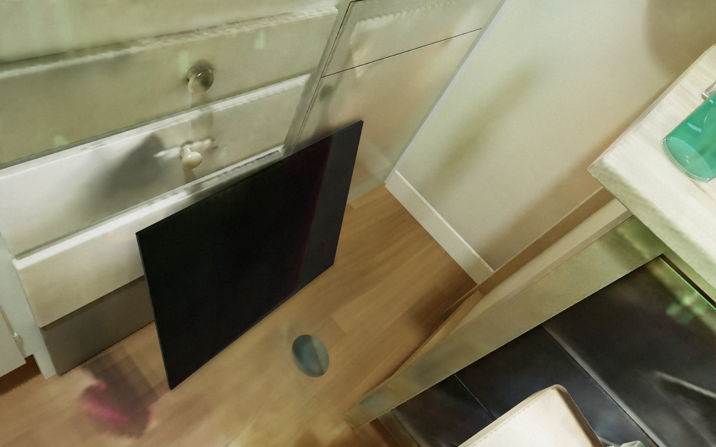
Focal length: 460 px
From the viewpoint of this photo, the kitchen drawer located at [132, 90] is 50.1 centimetres away.
Relative to the camera, the large black board located at [196, 283] sits at a depth of 87.3 centimetres.
Measured from the camera, the farther of pixel [66, 84] and pixel [583, 221] is pixel [583, 221].
